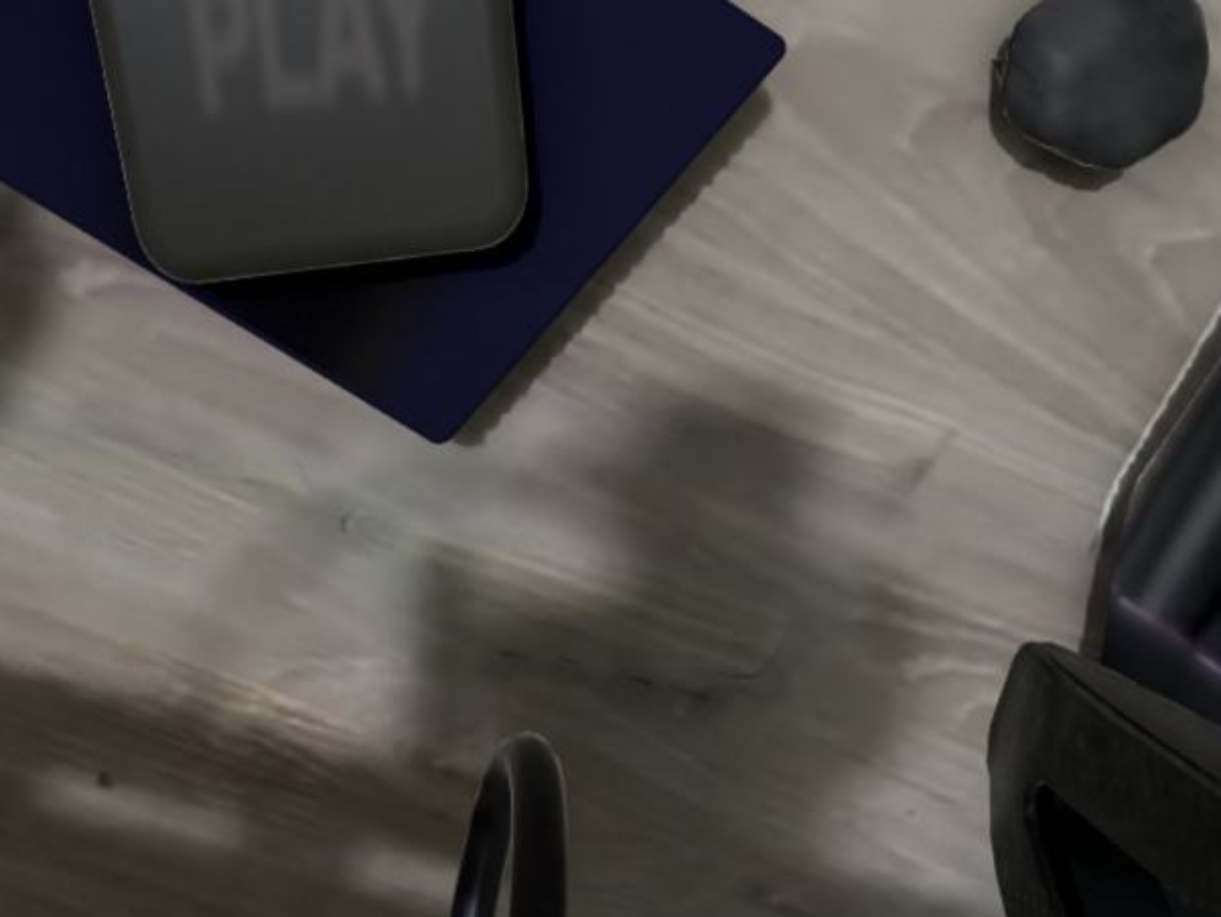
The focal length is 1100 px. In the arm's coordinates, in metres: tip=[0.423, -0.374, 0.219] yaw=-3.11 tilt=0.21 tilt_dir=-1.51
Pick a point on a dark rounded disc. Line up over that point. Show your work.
Dark rounded disc: pixel (1112, 100)
Where the gripper would land: (465, 295)
Offset right in the image ≈ 0.163 m
Offset up in the image ≈ 0.042 m
Image right, in the arm's axes = (cos(yaw), sin(yaw)) = (cos(-3.11), sin(-3.11)) = (-1.000, -0.032)
Image up, in the arm's axes = (-sin(yaw), cos(yaw)) = (0.032, -1.000)
Move = offset right · image right + offset up · image up = 0.163 · (-1.000, -0.032) + 0.042 · (0.032, -1.000) = (-0.162, -0.047) m
Goal = tip + move = (0.423, -0.374) + (-0.162, -0.047) = (0.261, -0.421) m
Distance to move = √((-0.162)² + (-0.047)²) = 0.169 m
Lined up before moving (within 0.02 m)? 0.169 ≥ 0.02, so no
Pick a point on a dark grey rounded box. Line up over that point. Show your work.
Dark grey rounded box: pixel (222, 33)
Where the gripper would land: (465, 295)
Offset right in the image ≈ -0.048 m
Offset up in the image ≈ 0.061 m
Image right, in the arm's axes = (cos(yaw), sin(yaw)) = (cos(-3.11), sin(-3.11)) = (-1.000, -0.032)
Image up, in the arm's axes = (-sin(yaw), cos(yaw)) = (0.032, -1.000)
Move = offset right · image right + offset up · image up = -0.048 · (-1.000, -0.032) + 0.061 · (0.032, -1.000) = (0.050, -0.059) m
Goal = tip + move = (0.423, -0.374) + (0.050, -0.059) = (0.473, -0.433) m
Distance to move = √(0.050² + (-0.059)²) = 0.077 m
Lined up before moving (within 0.02 m)? 0.077 ≥ 0.02, so no
